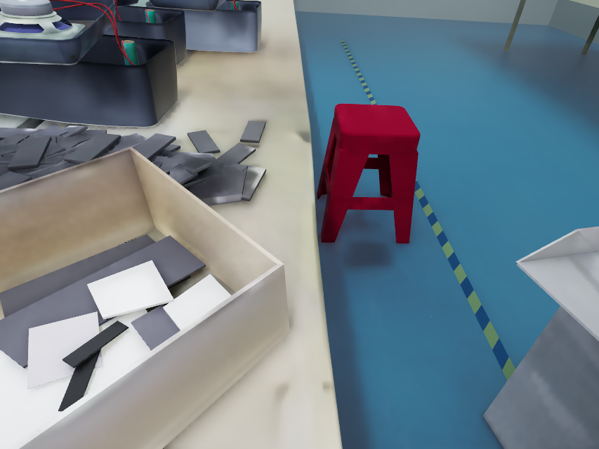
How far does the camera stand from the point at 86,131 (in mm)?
492

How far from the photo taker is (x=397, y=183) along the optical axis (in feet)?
4.474

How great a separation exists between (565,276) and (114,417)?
0.606 meters

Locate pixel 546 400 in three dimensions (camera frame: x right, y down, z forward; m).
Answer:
(0.513, 0.366, 0.760)

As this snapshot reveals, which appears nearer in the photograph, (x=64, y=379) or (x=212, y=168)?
(x=64, y=379)

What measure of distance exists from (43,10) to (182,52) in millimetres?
321

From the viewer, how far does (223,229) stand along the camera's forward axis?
0.263m

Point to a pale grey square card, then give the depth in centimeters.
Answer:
(45,368), 23.0 centimeters

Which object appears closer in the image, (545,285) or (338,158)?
(545,285)

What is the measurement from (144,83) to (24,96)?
0.519ft

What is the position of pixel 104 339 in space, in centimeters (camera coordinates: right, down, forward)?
(-12.2, 7.3, 24.3)

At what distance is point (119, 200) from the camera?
1.055 feet

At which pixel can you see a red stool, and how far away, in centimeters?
(393, 131), 127.7 centimeters

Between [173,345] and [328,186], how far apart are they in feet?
4.204

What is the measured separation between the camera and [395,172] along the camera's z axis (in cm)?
134.1

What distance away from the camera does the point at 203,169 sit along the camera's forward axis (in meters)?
0.392

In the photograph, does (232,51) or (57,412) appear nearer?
(57,412)

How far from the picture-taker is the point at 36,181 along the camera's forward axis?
0.271m

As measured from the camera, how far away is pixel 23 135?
1.469ft
